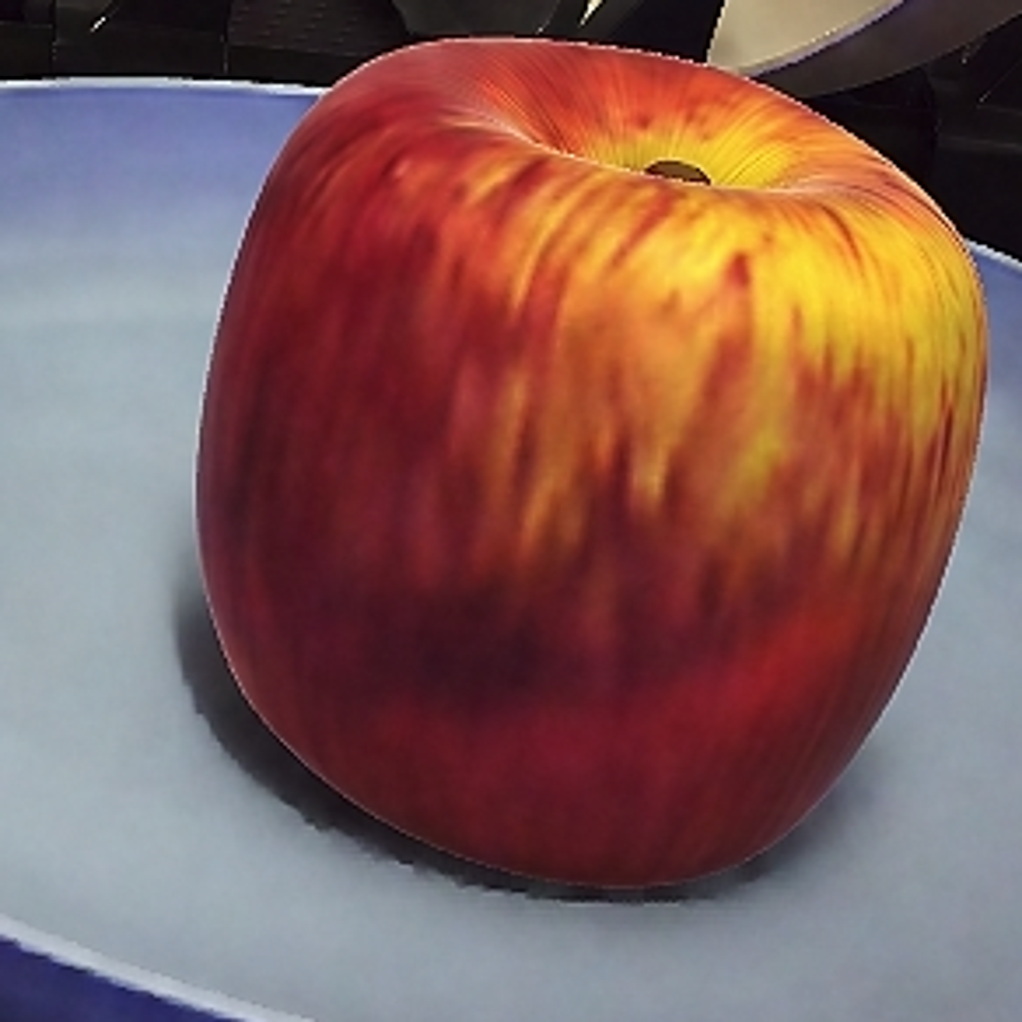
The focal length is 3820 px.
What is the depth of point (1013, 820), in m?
0.360
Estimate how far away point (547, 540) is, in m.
0.312
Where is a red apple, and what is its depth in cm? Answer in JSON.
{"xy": [621, 404], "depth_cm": 30.8}
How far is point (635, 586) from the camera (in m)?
0.312
